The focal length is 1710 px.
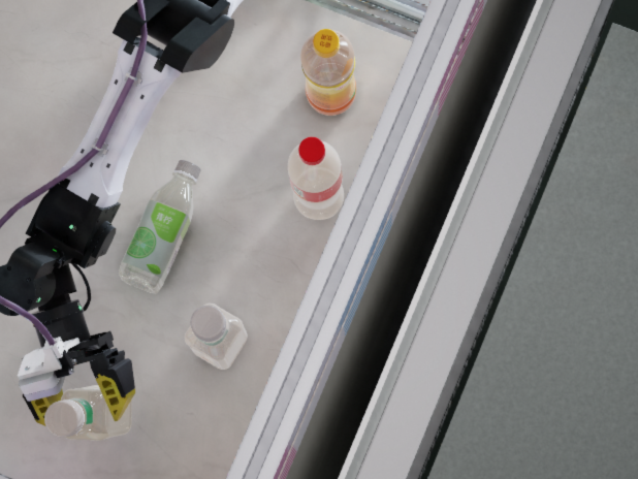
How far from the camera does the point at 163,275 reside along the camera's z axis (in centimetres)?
208.8

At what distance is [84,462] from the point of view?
81.99 inches

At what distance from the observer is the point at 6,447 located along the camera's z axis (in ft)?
6.857

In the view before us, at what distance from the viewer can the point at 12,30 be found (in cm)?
220.1

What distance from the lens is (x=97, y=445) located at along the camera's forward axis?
6.845ft

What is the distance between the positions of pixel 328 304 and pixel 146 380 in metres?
0.957

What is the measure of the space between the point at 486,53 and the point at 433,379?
422 millimetres

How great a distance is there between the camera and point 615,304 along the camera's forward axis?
6.889 feet

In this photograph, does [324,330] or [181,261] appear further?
[181,261]

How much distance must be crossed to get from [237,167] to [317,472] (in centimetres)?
77.8

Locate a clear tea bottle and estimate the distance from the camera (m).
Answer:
(219, 357), 2.009 m

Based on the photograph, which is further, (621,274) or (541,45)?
(621,274)

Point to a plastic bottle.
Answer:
(155, 256)

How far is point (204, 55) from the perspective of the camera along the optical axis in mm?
1881

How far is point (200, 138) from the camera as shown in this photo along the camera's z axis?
7.092 feet

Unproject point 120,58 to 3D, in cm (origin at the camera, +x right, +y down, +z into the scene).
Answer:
(-21.5, -19.6, 185.0)

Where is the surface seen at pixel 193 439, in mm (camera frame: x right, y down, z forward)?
(-153, 243, 2084)

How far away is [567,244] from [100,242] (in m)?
0.591
